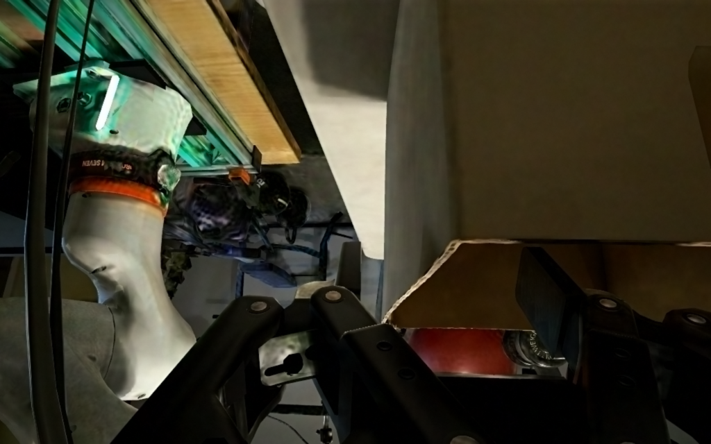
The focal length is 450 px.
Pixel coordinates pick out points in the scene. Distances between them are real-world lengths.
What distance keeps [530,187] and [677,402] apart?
0.213ft

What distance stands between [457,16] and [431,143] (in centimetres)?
3.8

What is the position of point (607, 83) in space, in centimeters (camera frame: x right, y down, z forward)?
(7.2, -4.0, 13.0)

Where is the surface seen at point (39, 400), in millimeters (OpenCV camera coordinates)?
(-80, 45, 115)

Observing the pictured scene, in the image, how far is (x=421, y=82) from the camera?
170mm

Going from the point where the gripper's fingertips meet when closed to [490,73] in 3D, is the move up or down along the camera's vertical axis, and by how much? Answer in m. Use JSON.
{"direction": "up", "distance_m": 0.058}

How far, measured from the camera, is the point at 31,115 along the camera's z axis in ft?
1.93

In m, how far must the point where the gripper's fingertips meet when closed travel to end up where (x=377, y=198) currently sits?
0.53

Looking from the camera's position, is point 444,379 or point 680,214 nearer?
point 444,379

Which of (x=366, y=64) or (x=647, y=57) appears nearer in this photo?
(x=647, y=57)

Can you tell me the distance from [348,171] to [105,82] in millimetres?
322

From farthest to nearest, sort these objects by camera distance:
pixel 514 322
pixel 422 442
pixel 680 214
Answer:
pixel 514 322, pixel 680 214, pixel 422 442

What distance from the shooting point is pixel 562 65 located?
13.2 centimetres

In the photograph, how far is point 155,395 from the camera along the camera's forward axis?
0.08 metres

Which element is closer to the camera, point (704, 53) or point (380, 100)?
point (704, 53)

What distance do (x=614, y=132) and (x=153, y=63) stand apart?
57.8cm

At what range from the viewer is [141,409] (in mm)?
80

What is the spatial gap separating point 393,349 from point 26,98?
0.69m

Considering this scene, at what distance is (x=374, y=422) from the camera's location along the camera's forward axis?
0.276 ft

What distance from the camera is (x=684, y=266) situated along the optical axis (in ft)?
0.97

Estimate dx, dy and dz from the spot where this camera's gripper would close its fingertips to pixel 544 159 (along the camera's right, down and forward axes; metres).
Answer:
(0.020, -0.032, -0.046)

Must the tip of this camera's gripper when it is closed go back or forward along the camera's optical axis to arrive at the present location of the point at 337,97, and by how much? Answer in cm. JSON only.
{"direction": "forward", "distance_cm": 26.9}

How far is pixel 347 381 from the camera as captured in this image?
9.9cm

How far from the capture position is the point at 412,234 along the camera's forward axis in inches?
7.24

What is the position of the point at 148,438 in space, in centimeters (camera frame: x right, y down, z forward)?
(-3.4, 3.5, 7.5)

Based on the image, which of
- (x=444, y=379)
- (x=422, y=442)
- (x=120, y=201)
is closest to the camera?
(x=422, y=442)

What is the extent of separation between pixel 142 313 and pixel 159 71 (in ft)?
0.99
